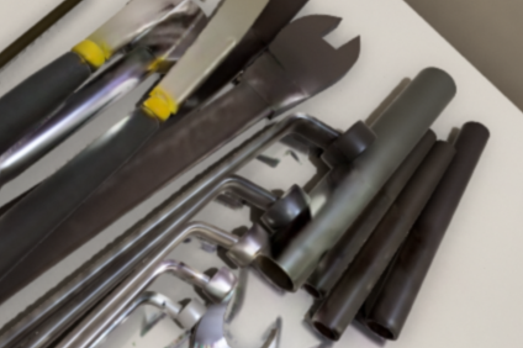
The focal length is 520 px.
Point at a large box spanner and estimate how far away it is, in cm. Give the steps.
Pixel: (415, 106)
Endpoints: (343, 163), (377, 191)
Size in pixels = √((377 − 343)² + (191 − 163)²) = 44 px
Actual size ≈ 2.3 cm
Depth = focal length × actual size / size in pixels = 520 × 2.3 / 44 = 27.2 cm
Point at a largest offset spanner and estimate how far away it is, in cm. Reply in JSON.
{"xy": [357, 140], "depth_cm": 26.8}
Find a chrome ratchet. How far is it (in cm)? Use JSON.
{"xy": [9, 165], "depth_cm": 22.9}
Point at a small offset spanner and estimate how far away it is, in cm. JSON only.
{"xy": [226, 278], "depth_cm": 23.2}
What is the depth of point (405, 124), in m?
0.286
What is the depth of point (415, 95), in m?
0.299
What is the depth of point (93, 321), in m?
0.210
